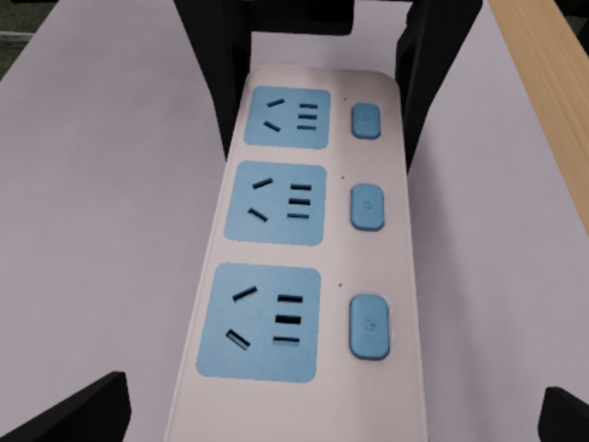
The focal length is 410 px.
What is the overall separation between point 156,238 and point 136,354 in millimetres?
78

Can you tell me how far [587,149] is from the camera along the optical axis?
35.8cm

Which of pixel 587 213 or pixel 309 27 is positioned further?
pixel 587 213

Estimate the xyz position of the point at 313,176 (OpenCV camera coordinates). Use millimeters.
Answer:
(7, -17, 155)

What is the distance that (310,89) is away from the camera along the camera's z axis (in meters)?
0.177

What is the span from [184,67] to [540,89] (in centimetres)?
36.0

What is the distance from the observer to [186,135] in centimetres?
35.3

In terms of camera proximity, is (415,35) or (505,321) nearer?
(415,35)

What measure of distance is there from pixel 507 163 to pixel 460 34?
8.57 inches

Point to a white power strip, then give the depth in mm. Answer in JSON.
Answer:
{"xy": [280, 361], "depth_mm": 124}

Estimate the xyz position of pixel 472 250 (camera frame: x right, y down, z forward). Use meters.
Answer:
(0.126, 0.020, 0.290)

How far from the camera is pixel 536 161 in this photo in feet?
1.079

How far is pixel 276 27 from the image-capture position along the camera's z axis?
0.654ft

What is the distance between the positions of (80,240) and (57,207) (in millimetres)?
38

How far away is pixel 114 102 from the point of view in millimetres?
377

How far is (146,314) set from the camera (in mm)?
276

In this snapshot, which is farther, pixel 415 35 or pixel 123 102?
pixel 123 102

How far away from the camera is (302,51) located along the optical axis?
1.343ft
